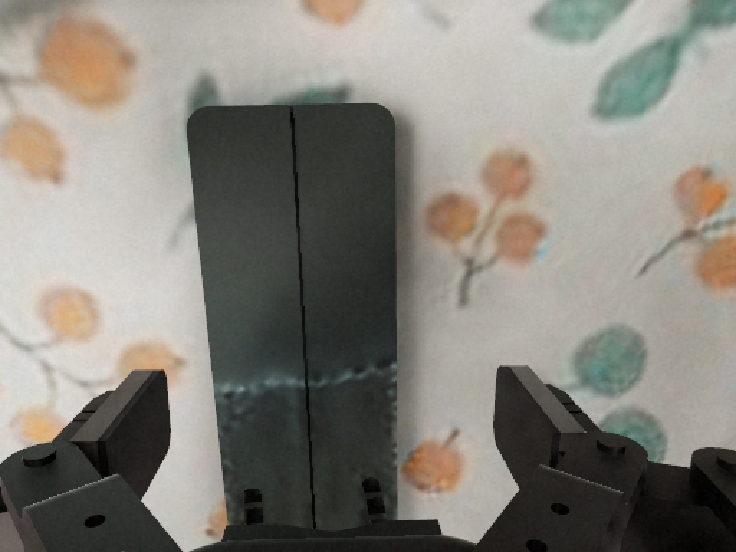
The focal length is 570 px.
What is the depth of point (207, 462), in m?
0.21
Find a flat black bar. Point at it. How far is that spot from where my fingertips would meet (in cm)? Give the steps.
Where the fingertips would meet: pixel (334, 394), depth ≈ 14.9 cm
Flat black bar: pixel (327, 396), depth ≈ 19.4 cm
Forward = object depth - fingertip depth = 19.4 - 14.9 = 4.5 cm
Right of the fingertips ≈ -0.5 cm
Down from the fingertips ≈ 1.0 cm
Total distance = √(forward² + right² + down²) = √(4.5² + (-0.5)² + 1.0²) = 4.6 cm
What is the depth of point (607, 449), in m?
0.10
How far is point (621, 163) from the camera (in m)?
0.20
